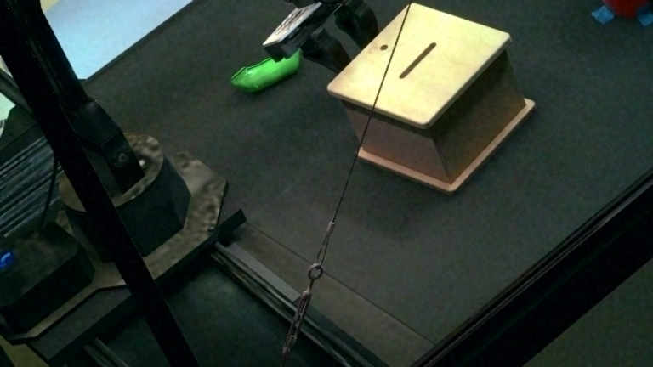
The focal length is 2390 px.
Question: Which has the larger distance to the camera, the spot at pixel (119, 69) or the spot at pixel (519, 298)?
Answer: spot at pixel (119, 69)

Question: camera to the spot at pixel (613, 274) distance pls
Report lengths in feet.
Answer: 8.3

Question: The spot at pixel (69, 66) is how far from the blue tape at pixel (601, 13)? Report lengths in feet.
Answer: 2.0

Question: What's the distance from my viewpoint to the blue tape at pixel (601, 13)? Report lengths in feet.
Answer: 8.9

Question: is the camera less than 20 feet away from the spot at pixel (69, 66)
Answer: Yes.

Question: What's the depth of the spot at pixel (527, 48) in this frame? Report lengths in feet.
Answer: 8.9

